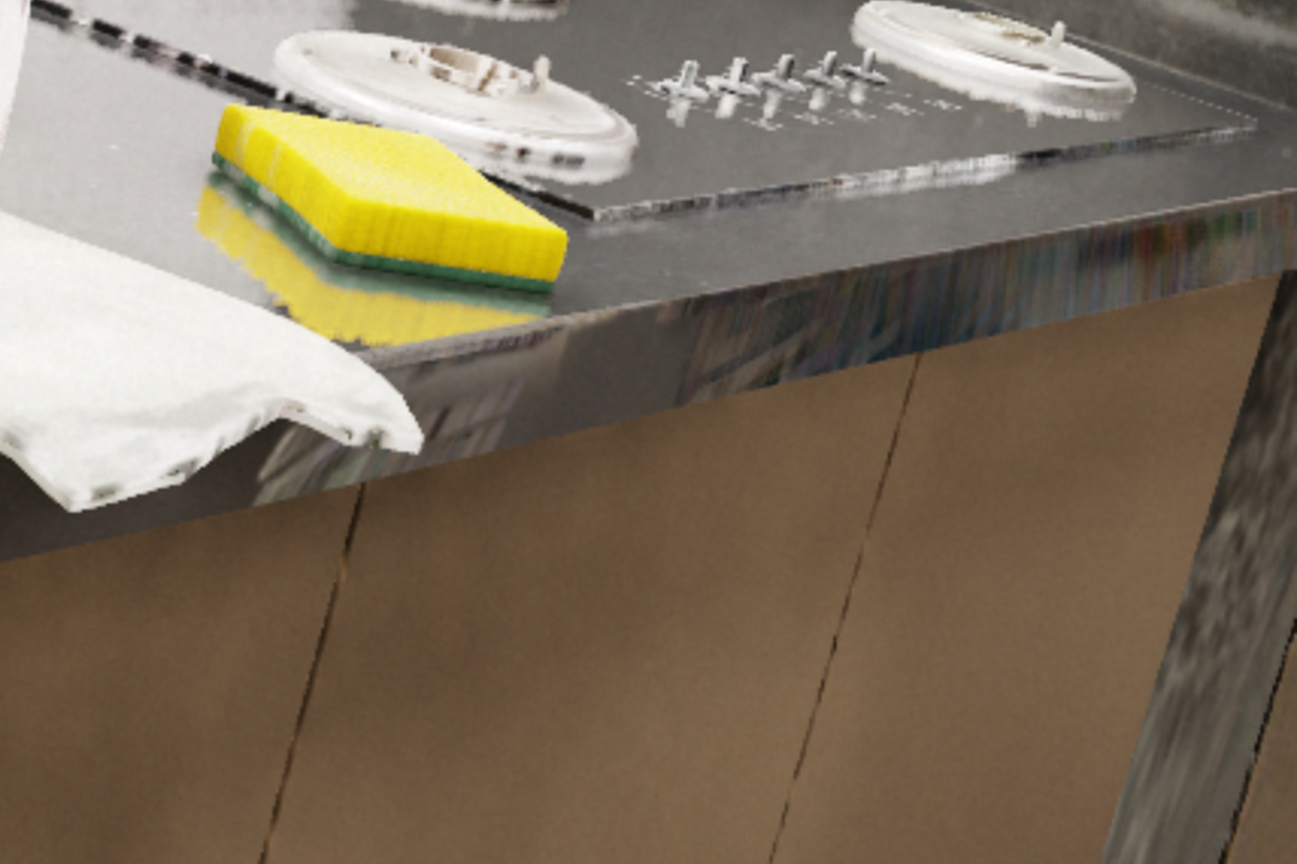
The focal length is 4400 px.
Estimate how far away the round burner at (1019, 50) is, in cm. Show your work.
Real size ≈ 13.3 cm
Opposite edges: (855, 18), (1126, 72)
Apparent size = √((1126 − 855)² + (72 − 18)²) = 276 px
Distance from the camera = focal length × real size ÷ apparent size = 4400 × 13.3 ÷ 276 = 212.0 cm
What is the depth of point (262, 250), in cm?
132.8
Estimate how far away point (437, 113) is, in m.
1.542
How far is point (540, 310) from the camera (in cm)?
134.4
